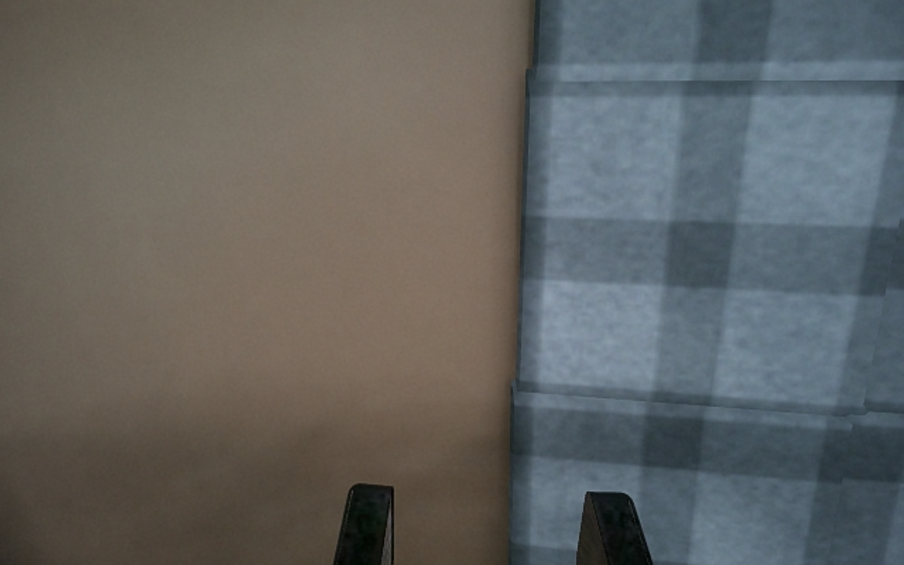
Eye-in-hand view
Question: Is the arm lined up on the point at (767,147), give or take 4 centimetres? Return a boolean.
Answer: False

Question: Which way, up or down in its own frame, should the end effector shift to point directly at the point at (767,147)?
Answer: Up.

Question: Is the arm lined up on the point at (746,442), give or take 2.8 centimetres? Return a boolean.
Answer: False

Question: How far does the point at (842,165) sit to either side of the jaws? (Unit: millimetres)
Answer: Right by 71 millimetres.

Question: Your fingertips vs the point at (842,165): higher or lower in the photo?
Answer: Lower.

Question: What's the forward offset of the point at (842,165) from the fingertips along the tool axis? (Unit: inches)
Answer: 1.5 inches.

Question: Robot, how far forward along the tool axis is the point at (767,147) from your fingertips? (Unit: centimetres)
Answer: 4.2 centimetres.

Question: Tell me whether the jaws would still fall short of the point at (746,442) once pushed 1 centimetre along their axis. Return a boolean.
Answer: True

